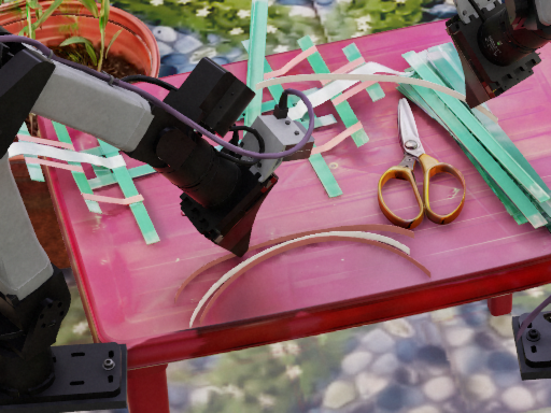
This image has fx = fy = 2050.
(1) please estimate depth for the surface at 112,301
Reply in plain English.
Solution: Approximately 7.3 ft.
(2) please estimate depth for the pink strip at 344,238
Reply in plain English.
Solution: Approximately 7.5 ft.
(3) please estimate depth for the white strip at 241,266
Reply in plain English.
Solution: Approximately 7.4 ft.
(4) please estimate depth for the green strip at 520,203
Reply in plain English.
Solution: Approximately 7.6 ft.
(5) please estimate depth for the brown handled scissors at 405,126
Reply in plain English.
Solution: Approximately 7.9 ft.
(6) please estimate depth for the surface at 138,169
Reply in plain English.
Solution: Approximately 7.9 ft.
